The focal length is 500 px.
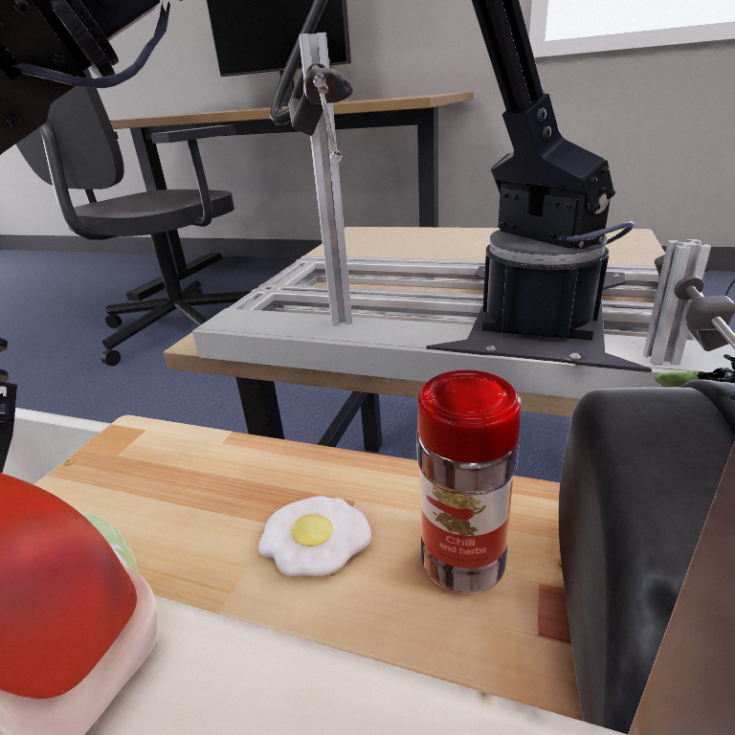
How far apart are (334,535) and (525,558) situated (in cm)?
10.1

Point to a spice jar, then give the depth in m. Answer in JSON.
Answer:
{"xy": [479, 534], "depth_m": 0.221}

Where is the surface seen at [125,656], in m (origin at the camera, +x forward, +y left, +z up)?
(0.077, 0.038, -0.045)

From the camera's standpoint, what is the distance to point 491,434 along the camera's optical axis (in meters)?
0.194

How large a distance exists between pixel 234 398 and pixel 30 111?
1259 mm

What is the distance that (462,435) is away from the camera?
195mm

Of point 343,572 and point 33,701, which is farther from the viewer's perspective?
point 343,572

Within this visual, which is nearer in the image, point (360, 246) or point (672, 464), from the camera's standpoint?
point (672, 464)

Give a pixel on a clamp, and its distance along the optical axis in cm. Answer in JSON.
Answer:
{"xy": [320, 79], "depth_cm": 32.1}

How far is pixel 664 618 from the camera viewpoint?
0.125m

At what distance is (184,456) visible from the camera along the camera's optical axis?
1.161 feet

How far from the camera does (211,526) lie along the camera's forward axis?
0.292 m

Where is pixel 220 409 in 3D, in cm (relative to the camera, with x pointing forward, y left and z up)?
(140.1, 41.4, -11.7)

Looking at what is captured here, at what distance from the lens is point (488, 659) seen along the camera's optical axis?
213mm

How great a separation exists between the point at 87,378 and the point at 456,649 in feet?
5.578

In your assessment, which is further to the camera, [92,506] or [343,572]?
[92,506]

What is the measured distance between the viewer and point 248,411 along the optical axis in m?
0.663

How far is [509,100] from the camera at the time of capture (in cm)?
35.6

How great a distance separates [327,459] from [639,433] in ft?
0.697
